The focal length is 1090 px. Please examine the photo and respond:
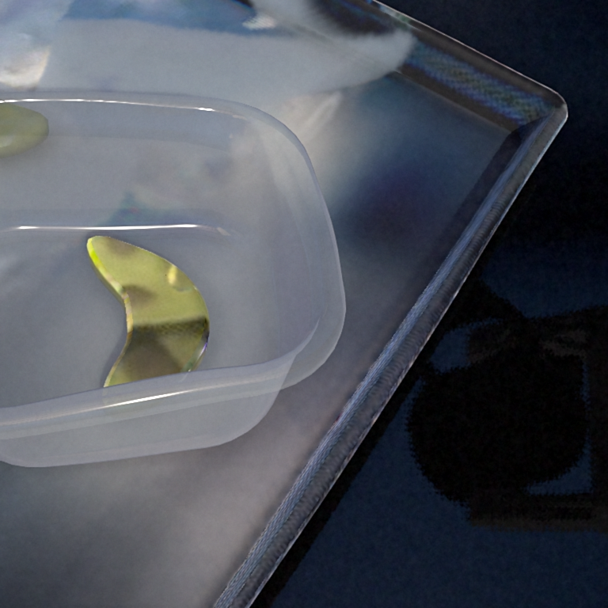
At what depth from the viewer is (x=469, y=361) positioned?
284 mm

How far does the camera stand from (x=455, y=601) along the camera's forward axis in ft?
0.801

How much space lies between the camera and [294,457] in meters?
0.257

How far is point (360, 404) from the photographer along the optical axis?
0.250 metres

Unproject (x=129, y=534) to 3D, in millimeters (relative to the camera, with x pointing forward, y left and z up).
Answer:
(240, 39, -51)

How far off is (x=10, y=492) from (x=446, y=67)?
18.3 cm

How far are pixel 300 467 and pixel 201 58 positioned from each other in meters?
0.142

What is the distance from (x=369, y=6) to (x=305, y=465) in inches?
6.09

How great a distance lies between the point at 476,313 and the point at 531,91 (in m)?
0.076

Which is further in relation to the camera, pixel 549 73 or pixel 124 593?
pixel 549 73

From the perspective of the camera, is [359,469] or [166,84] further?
[166,84]

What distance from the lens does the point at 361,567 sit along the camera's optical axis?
0.806 ft

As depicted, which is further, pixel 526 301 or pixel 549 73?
pixel 549 73

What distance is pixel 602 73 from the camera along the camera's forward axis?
14.21 inches

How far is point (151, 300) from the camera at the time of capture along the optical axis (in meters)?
0.266

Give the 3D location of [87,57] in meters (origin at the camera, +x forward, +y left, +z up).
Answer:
(0.328, 0.065, 0.074)

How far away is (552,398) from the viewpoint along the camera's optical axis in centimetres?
28.0

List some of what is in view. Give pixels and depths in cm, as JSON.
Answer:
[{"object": "green crescent", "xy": [177, 346], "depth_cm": 26.0}]
